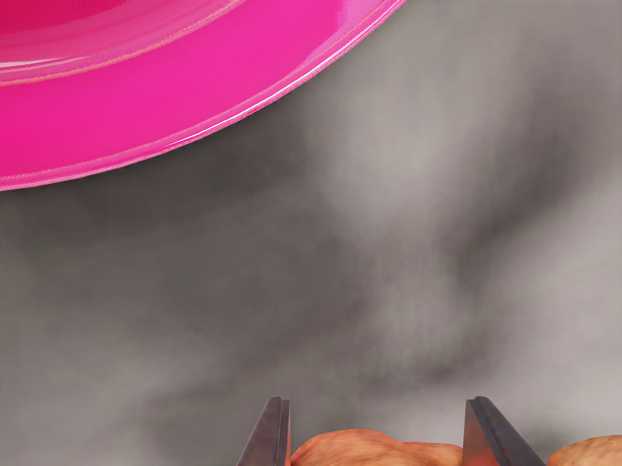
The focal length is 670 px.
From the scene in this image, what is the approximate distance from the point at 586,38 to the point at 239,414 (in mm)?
108

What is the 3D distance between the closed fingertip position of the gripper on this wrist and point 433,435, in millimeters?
82

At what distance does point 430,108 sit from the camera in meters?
0.13

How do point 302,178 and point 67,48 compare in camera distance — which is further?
point 302,178

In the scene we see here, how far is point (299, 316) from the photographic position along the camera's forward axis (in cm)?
14.3

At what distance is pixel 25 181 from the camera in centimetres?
9.4

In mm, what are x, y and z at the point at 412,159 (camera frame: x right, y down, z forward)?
(20, -14, 131)

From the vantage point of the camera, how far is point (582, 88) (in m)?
0.13

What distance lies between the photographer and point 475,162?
0.13m

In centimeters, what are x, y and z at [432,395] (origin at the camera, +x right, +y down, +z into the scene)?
(2.9, 4.0, 16.2)

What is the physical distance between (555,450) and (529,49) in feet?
0.37

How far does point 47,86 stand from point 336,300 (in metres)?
0.07

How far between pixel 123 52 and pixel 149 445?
0.09 m

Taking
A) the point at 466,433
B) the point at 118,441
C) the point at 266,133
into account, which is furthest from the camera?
the point at 118,441

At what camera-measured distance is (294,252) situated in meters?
0.14

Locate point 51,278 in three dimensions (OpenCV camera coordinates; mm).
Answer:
(-50, 9, 128)

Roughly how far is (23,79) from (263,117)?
4.0 cm

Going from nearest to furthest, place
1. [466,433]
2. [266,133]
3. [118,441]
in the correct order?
[466,433] < [266,133] < [118,441]

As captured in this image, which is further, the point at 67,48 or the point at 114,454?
the point at 114,454

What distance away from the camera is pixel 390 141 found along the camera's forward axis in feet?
0.42

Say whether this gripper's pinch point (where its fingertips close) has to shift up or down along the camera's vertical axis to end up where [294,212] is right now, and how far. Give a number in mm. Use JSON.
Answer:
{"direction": "up", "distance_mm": 32}

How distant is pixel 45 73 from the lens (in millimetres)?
104

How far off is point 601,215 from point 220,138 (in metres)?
0.09

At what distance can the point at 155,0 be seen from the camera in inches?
4.12

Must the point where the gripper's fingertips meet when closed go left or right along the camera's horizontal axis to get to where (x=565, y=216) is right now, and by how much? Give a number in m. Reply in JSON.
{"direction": "right", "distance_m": 0.045}

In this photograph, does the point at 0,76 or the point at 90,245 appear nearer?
the point at 0,76

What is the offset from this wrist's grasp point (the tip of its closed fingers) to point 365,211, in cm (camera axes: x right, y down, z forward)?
(0.1, -3.2, 4.2)
